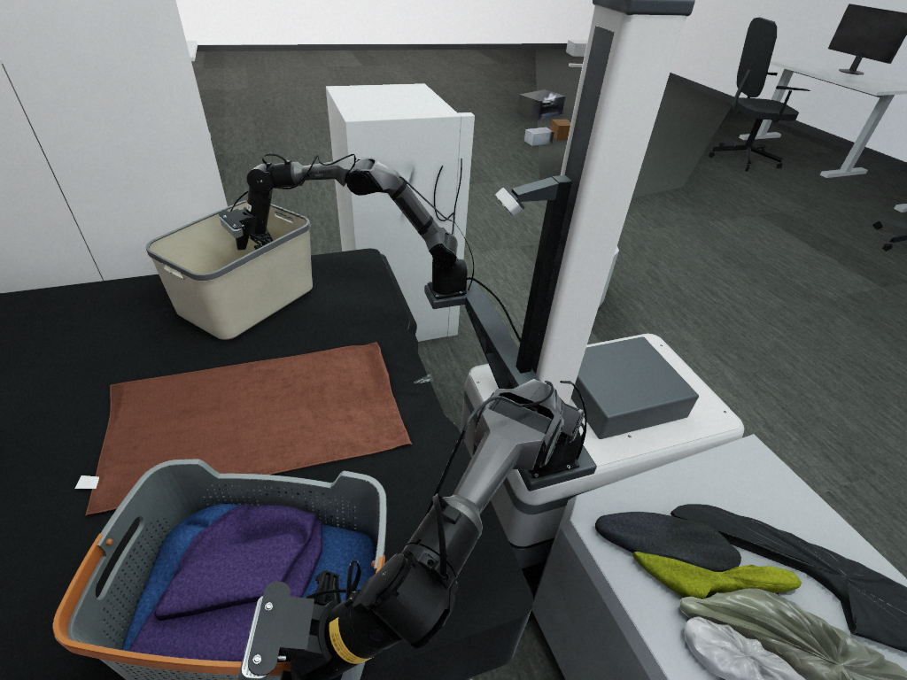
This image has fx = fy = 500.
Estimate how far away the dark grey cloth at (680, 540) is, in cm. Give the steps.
Actual span ~ 30.2 cm
Edge pixels: (596, 521), (740, 554)
Span in the image = sqrt((740 - 596)**2 + (554 - 521)**2) = 148 px
Depth = focal length * actual span / span in the image = 500 * 30.2 / 148 = 102.0 cm
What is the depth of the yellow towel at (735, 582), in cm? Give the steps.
Actual span ~ 29.5 cm
Edge pixels: (649, 573), (795, 589)
Span in the image = sqrt((795 - 649)**2 + (589 - 573)**2) = 147 px
Depth = focal length * actual span / span in the image = 500 * 29.5 / 147 = 100.3 cm
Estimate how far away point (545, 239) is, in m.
1.030
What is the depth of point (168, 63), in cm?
126.6
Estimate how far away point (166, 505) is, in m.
0.790
